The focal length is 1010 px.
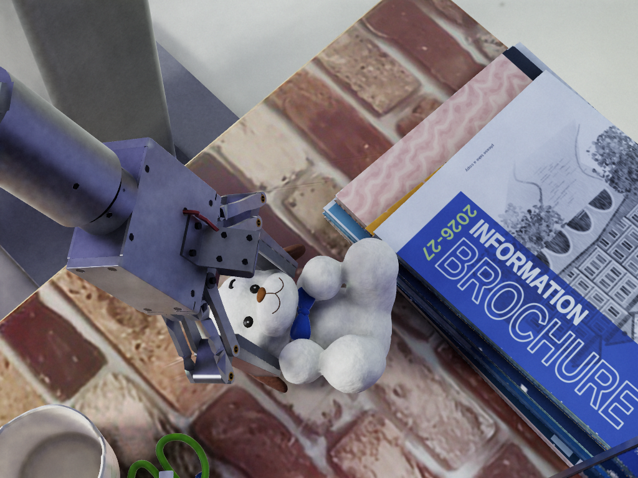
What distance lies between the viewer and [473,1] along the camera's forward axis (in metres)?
1.83

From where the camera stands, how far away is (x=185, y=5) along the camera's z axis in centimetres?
179.1

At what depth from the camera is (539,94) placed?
2.669ft

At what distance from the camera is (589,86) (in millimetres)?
1775

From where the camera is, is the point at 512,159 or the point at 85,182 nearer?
the point at 85,182

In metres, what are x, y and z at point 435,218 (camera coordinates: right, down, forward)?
(0.089, -0.016, 0.768)

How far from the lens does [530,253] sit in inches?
30.02

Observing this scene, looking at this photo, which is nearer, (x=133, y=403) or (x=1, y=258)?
(x=133, y=403)

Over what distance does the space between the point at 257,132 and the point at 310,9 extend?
1009mm

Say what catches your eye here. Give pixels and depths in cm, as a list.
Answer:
- green scissors [206, 470]: 72.6 cm
- dark blue booklet [442, 309]: 75.8 cm

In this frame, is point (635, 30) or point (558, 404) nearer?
point (558, 404)

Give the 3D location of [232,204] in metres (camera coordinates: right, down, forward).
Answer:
(-0.057, -0.023, 0.670)

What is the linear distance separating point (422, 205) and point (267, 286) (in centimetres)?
14.7

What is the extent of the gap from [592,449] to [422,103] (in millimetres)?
321

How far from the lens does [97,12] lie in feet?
3.68

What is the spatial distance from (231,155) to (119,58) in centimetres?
45.3

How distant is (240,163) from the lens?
83.5cm

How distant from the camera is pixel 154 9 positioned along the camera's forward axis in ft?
5.86
